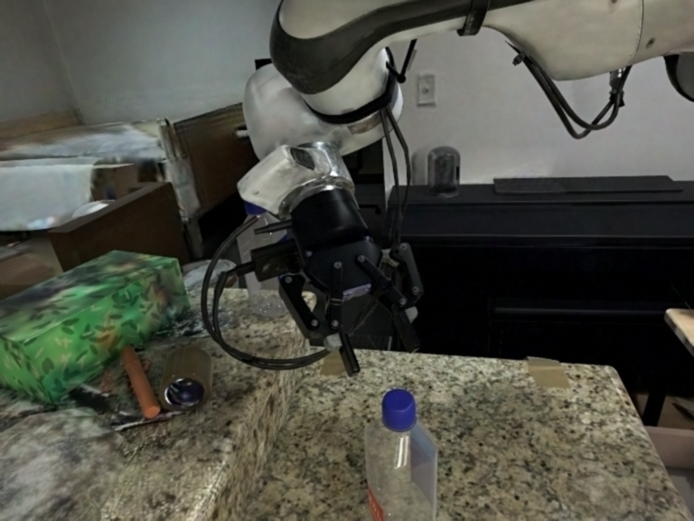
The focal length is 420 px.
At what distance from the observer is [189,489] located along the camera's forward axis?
0.39 m

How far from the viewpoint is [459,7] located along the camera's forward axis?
0.34 metres

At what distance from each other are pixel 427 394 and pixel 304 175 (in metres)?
0.39

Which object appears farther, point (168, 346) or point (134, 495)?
point (168, 346)

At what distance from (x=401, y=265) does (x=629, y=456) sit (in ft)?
1.22

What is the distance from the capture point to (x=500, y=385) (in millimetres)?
627

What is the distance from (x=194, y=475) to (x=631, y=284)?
1.58 metres

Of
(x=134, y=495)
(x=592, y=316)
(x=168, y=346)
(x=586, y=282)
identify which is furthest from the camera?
(x=586, y=282)

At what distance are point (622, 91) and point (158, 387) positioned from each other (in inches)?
24.82

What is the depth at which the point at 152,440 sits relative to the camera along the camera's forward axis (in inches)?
17.43

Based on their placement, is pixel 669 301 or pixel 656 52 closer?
pixel 656 52

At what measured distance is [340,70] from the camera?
36.5 centimetres

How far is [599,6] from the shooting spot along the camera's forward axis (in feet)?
1.14

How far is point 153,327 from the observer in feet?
2.01

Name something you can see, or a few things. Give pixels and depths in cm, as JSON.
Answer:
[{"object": "translucent domed cylinder", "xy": [436, 184], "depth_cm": 156.4}, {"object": "clear bottle", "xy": [403, 494], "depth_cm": 38.5}, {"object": "green box", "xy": [54, 351], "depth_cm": 49.4}, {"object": "orange marker", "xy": [126, 352], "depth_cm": 55.1}, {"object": "black furniture", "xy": [521, 292], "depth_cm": 149.7}]

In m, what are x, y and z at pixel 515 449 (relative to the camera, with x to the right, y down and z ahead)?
(0.212, 0.238, 0.528)

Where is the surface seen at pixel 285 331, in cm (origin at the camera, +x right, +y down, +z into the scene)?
(-8.8, 10.1, 59.8)

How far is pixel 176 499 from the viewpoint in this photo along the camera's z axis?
380 mm
